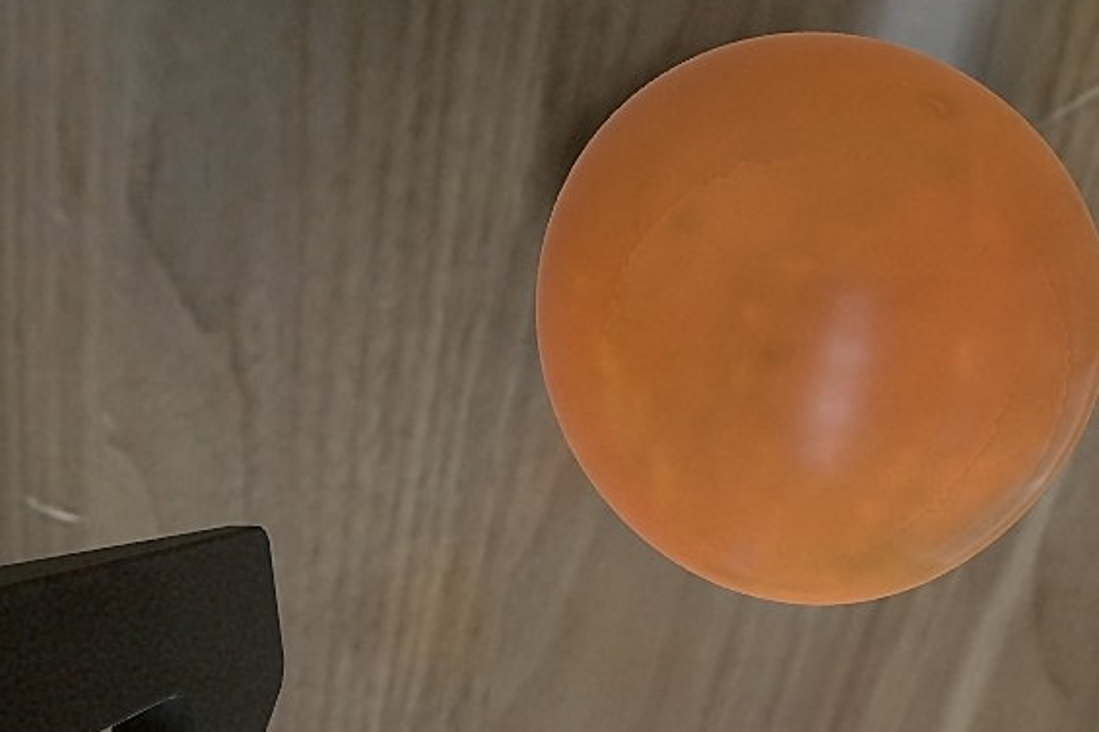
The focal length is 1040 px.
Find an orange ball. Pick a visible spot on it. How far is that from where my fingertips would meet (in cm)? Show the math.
Where the fingertips would meet: at (821, 598), depth ≈ 8.5 cm
Orange ball: at (855, 311), depth ≈ 11.0 cm
Ahead = object depth − fingertip depth = 11.0 − 8.5 = 2.5 cm
Right of the fingertips ≈ 0.6 cm
Down from the fingertips ≈ -2.4 cm
Total distance = √(ahead² + right² + down²) = √(2.5² + 0.6² + (-2.4)²) = 3.5 cm
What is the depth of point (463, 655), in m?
0.207
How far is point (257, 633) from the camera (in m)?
0.081
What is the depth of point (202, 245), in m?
0.183
